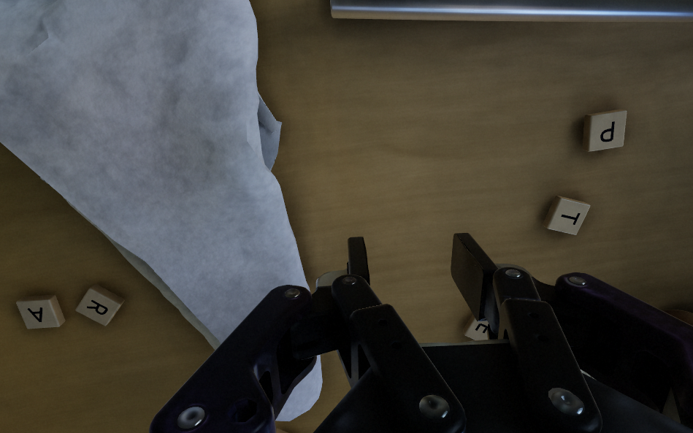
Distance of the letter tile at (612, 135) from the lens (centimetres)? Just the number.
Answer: 20
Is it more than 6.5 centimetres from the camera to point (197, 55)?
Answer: yes
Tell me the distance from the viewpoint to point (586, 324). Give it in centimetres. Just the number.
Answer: 12
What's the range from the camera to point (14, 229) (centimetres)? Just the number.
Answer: 21
